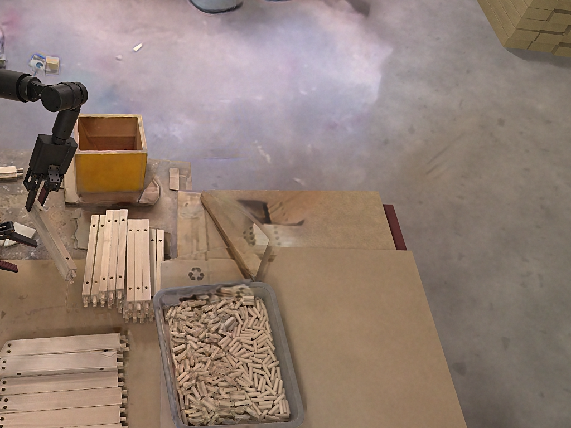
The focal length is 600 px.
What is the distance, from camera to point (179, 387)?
1.444 m

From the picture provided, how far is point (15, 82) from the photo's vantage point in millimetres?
1439

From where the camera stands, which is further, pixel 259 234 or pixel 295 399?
pixel 259 234

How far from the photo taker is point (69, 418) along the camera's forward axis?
1.423 meters

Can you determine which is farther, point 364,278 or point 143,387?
point 364,278

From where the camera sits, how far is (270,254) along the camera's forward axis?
1771mm

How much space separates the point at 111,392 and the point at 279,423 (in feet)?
1.392

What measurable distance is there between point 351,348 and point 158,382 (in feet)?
1.709

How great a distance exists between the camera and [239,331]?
1574mm

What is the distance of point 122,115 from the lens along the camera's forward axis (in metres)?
1.871

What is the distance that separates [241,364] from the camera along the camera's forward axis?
152.1cm

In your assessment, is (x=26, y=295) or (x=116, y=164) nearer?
(x=26, y=295)

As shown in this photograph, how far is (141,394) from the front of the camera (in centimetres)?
151.5

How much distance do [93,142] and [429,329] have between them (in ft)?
3.902

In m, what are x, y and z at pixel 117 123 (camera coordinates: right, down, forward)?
(-0.527, -0.285, 1.879)

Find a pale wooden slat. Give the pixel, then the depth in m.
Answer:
[64, 263], 1.502 m

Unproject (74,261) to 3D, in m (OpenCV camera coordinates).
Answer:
(-0.602, 0.136, 1.705)

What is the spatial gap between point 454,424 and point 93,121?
1.365m
